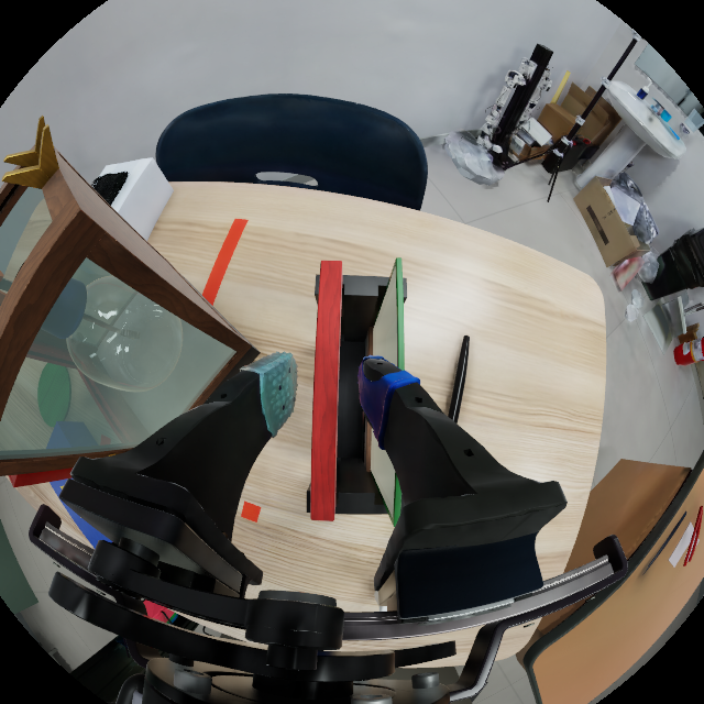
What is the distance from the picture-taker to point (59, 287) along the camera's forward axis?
0.219ft

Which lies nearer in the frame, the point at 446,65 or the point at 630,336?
the point at 446,65

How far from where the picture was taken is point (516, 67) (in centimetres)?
79.2

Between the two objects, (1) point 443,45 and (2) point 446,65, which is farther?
(2) point 446,65

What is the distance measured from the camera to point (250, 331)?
0.308 m

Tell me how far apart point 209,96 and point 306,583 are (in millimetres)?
1149

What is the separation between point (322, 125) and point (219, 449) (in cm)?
42.6

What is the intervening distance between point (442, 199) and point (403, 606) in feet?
4.678

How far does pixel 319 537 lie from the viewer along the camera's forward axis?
0.267 m

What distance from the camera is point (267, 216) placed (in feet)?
1.107

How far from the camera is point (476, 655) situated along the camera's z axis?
3.4 centimetres

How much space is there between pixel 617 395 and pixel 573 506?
1.270 metres

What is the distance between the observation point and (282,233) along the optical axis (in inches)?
13.09

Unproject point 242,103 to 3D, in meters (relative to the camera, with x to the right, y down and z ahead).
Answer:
(-0.162, -0.368, 0.307)

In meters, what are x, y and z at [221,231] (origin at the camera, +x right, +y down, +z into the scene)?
(-0.168, -0.155, 0.333)

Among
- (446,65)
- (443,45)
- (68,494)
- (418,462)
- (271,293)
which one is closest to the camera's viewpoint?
(68,494)

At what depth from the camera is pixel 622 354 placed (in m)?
1.071

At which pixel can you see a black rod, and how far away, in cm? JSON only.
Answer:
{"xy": [463, 362], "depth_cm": 29.5}
